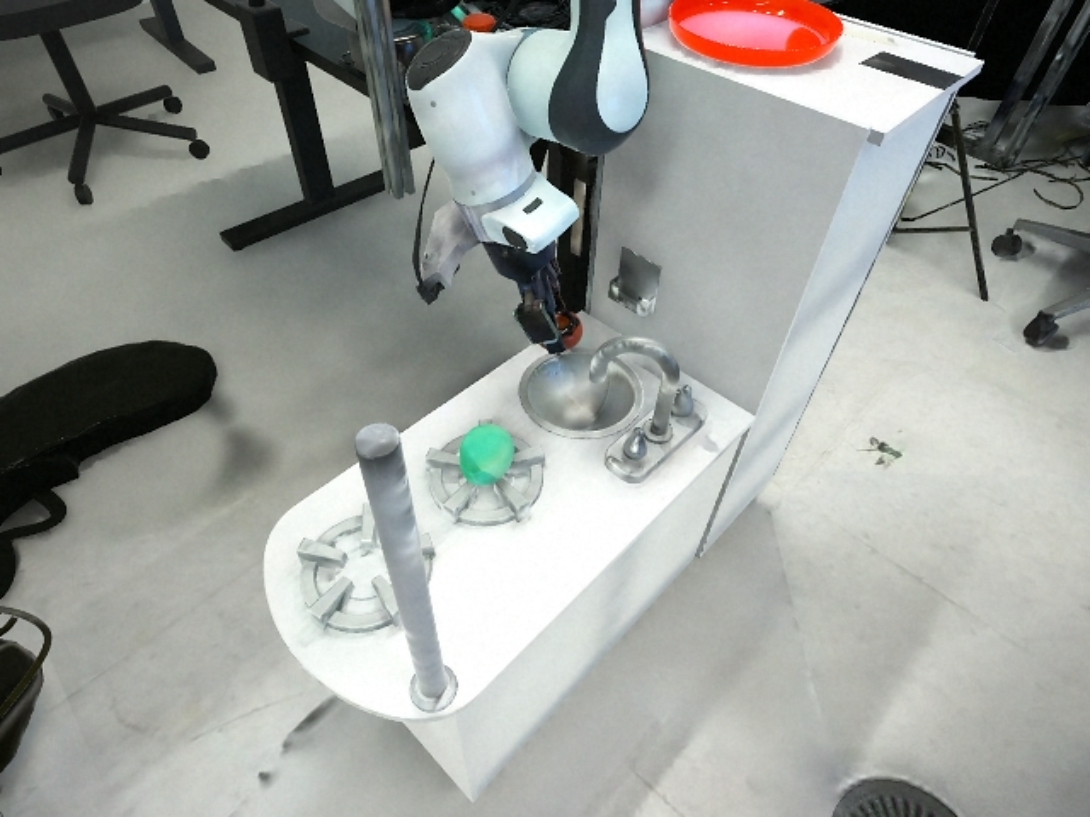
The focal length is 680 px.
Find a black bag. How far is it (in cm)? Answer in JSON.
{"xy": [131, 399], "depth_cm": 135.0}
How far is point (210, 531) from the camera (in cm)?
123.9
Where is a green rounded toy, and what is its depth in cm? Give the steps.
Pixel: (482, 443)
Edge pixels: (487, 424), (487, 485)
Apparent size = 485 - 424 = 61 px
True size ≈ 6.7 cm
Distance = focal length · true size / apparent size = 680 · 6.7 / 61 = 74.7 cm
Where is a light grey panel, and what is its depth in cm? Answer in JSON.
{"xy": [602, 159], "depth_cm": 81.9}
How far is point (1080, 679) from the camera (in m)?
1.099
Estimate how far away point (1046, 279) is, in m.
1.832
